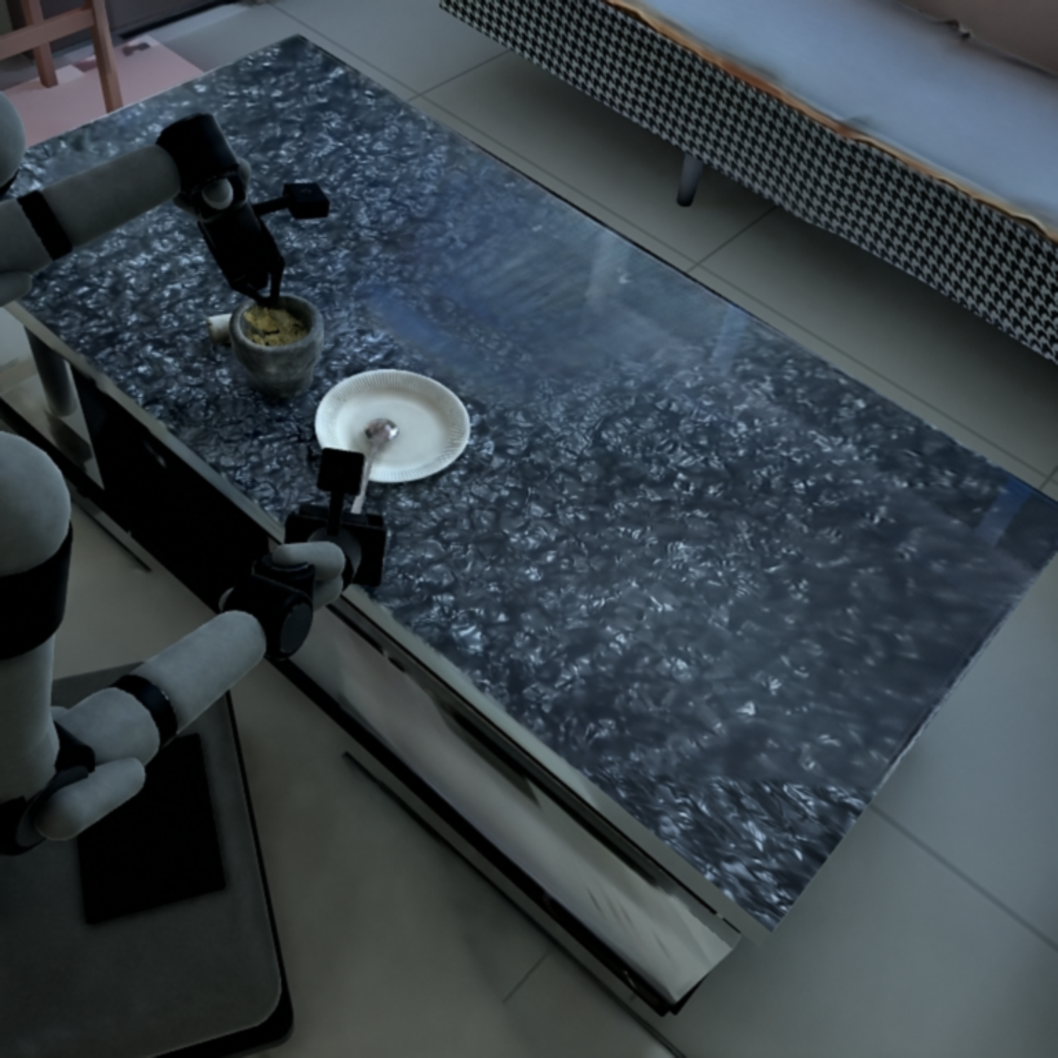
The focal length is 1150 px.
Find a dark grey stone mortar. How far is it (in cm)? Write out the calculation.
Pixel: (255, 318)
Endpoints: (231, 345), (323, 345)
Size in the image = 323 - 231 = 92 px
Actual size ~ 10.6 cm
Distance = focal length * actual size / size in the image = 1150 * 10.6 / 92 = 132.5 cm
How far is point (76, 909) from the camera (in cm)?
125.3
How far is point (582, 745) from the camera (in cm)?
115.5
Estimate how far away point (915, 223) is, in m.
2.036
